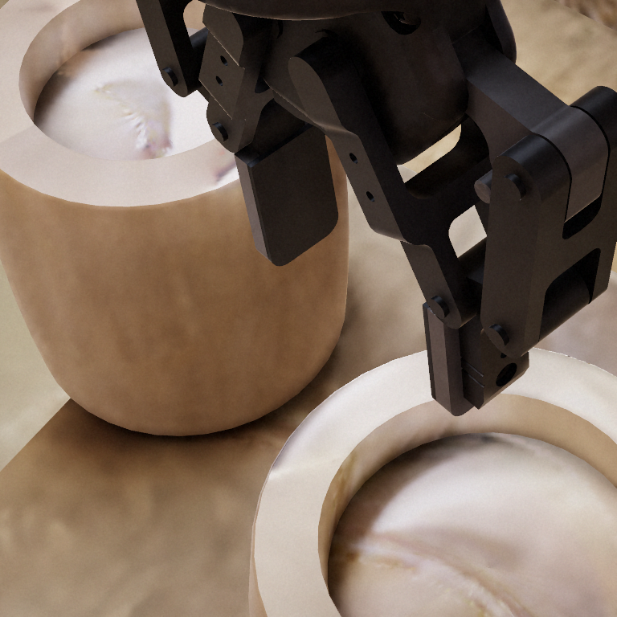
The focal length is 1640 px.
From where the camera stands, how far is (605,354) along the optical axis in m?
0.626

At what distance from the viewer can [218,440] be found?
2.039ft

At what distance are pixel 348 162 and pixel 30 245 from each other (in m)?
0.242

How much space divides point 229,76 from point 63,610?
29.5 centimetres

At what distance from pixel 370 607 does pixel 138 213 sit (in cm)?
14.9

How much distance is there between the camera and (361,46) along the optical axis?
12.00 inches

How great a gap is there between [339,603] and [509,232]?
17.7 centimetres

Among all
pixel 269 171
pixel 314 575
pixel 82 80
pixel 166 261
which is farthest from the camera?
pixel 82 80

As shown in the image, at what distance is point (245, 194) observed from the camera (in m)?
0.396

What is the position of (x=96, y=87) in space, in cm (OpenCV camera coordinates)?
(-7.4, -7.7, 57.5)

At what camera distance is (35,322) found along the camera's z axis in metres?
0.592

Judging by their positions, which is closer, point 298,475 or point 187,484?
point 298,475

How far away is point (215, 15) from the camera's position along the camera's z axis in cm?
32.8

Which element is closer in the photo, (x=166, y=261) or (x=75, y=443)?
(x=166, y=261)

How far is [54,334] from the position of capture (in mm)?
585

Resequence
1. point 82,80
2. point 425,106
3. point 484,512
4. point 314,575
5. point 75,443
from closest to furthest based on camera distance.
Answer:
1. point 425,106
2. point 314,575
3. point 484,512
4. point 82,80
5. point 75,443

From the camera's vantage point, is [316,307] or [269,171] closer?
[269,171]

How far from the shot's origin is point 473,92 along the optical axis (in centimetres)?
29.5

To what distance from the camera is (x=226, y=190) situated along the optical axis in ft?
1.695

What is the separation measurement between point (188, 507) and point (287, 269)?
104 mm

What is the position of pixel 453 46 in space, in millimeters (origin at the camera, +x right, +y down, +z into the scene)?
(26, -47, 297)

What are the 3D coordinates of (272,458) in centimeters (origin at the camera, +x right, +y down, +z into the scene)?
(-1.3, 5.6, 61.4)

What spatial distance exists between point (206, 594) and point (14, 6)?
0.716 ft
